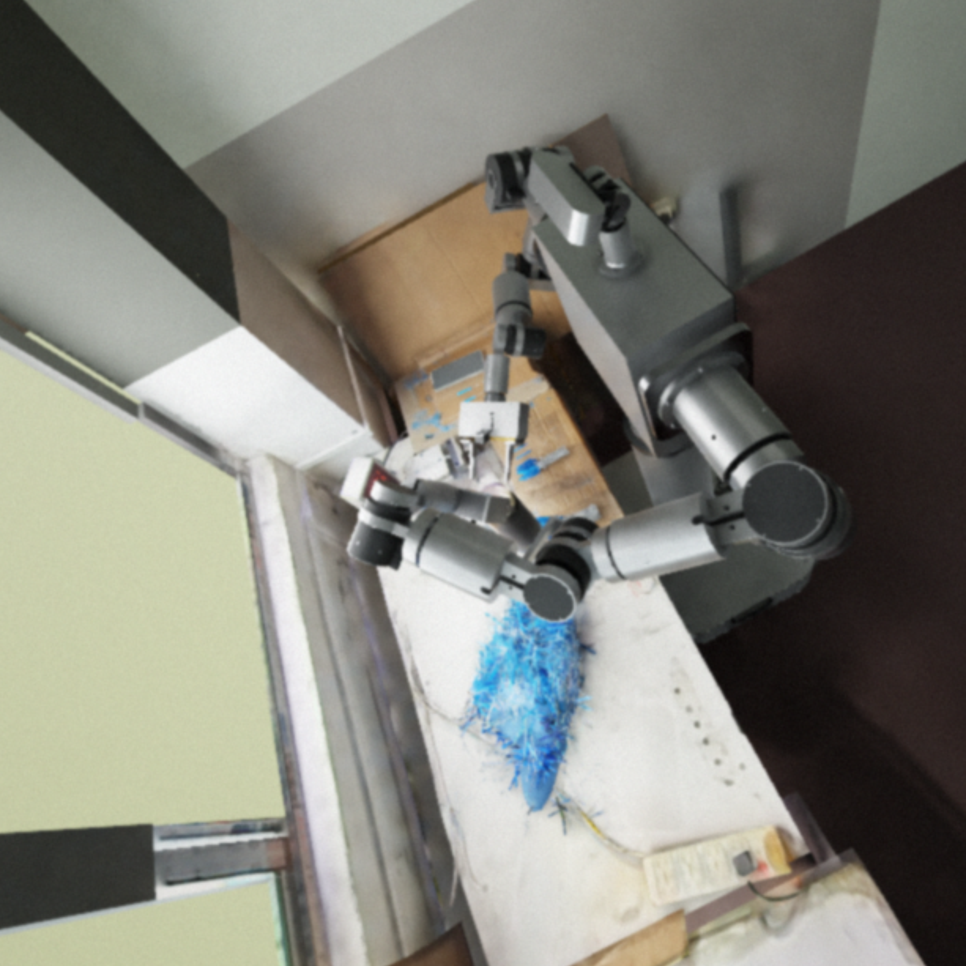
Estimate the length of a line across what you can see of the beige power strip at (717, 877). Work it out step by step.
Real size ≈ 23.5 cm
Opposite edges: (650, 894), (787, 860)
Size in the image = √((787 - 650)² + (894 - 860)²) = 141 px
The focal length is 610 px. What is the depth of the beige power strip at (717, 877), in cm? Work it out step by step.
Depth = focal length · real size / size in the image = 610 · 23.5 / 141 = 101.7 cm
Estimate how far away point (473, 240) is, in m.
1.699
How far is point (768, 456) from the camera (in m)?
0.722
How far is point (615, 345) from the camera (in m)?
0.811
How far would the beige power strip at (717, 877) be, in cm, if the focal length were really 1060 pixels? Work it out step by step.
Depth = focal length · real size / size in the image = 1060 · 23.5 / 141 = 176.7 cm
